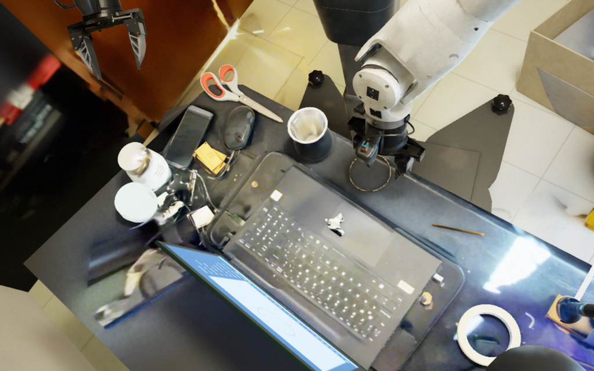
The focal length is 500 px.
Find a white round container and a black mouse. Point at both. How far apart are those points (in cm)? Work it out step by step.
White round container: at (141, 208), depth: about 108.0 cm
Black mouse: at (235, 138), depth: about 112.8 cm
Gap across the image: about 24.8 cm
Depth gap = 112.8 - 108.0 = 4.8 cm
Straight-line distance = sqrt(gap across the image^2 + depth gap^2) = sqrt(24.8^2 + 4.8^2) = 25.3 cm
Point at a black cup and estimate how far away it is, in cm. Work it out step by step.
Pixel: (317, 146)
Edge pixels: (301, 108), (318, 159)
Span in the image = sqrt((318 - 301)^2 + (159 - 108)^2) = 54 px
Real span: about 11.5 cm
Distance from the camera = focal length * real span / span in the image = 500 * 11.5 / 54 = 106.5 cm
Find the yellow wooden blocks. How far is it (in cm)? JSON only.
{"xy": [205, 149], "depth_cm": 115.5}
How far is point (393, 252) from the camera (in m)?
0.96
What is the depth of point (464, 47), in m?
0.63
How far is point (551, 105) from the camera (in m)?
1.81
